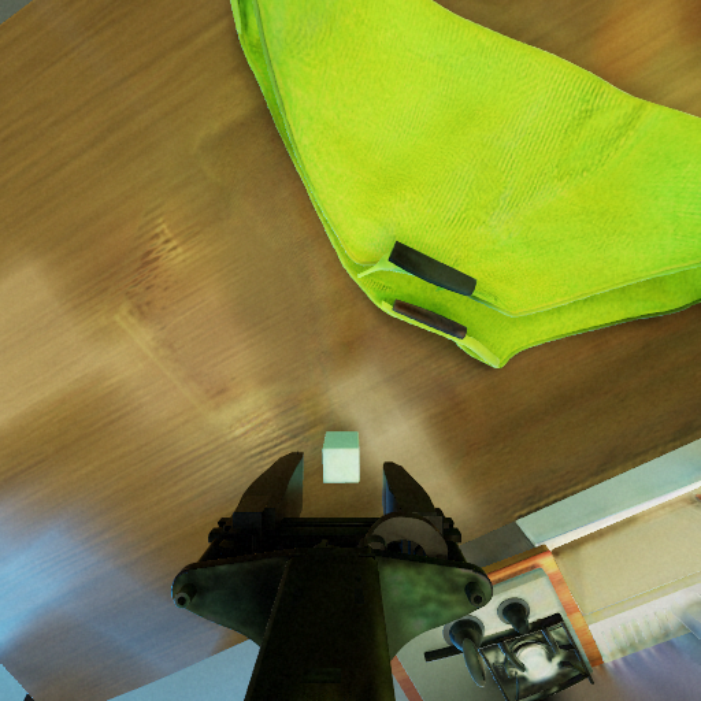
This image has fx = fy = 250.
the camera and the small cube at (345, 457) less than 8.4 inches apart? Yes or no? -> yes
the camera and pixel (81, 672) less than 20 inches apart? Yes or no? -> yes
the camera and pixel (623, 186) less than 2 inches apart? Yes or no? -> no
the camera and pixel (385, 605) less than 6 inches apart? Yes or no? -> yes
